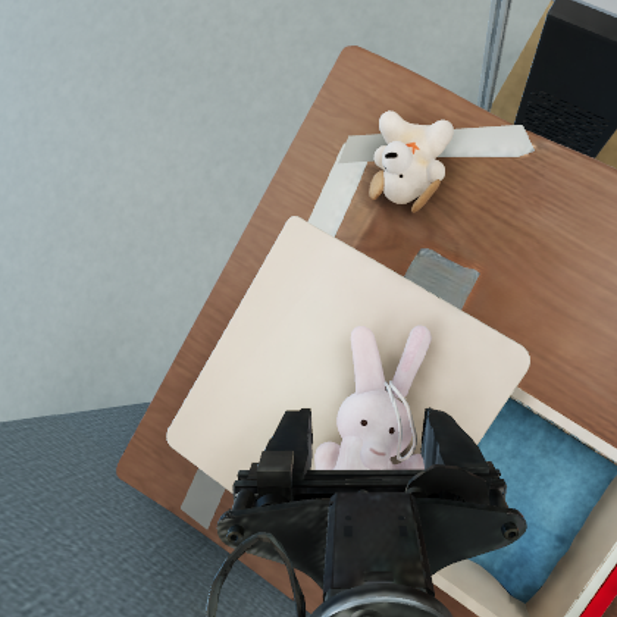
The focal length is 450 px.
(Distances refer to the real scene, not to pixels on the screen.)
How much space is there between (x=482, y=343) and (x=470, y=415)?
37mm

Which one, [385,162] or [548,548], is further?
[385,162]

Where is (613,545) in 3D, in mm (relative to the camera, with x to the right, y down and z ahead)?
(156, 122, 202)

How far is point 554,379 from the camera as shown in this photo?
294mm

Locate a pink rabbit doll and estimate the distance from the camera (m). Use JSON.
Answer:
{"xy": [387, 419], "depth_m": 0.204}

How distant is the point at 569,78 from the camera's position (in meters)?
0.638

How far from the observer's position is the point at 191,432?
26.0 cm

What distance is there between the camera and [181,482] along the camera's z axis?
0.369 m

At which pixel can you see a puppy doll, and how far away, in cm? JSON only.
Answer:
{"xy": [410, 169], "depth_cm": 31.5}

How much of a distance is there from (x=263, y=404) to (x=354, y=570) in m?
0.143

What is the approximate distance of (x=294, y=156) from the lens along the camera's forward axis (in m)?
0.373

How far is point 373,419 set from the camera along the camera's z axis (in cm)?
20.3

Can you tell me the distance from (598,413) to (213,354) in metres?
0.260

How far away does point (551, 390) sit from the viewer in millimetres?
294

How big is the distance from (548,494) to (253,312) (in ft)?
0.681

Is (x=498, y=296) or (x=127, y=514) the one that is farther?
(x=127, y=514)

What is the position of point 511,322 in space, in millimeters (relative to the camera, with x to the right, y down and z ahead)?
(148, 11, 308)

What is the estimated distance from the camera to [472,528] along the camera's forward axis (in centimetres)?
13.6

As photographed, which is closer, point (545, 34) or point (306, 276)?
point (306, 276)
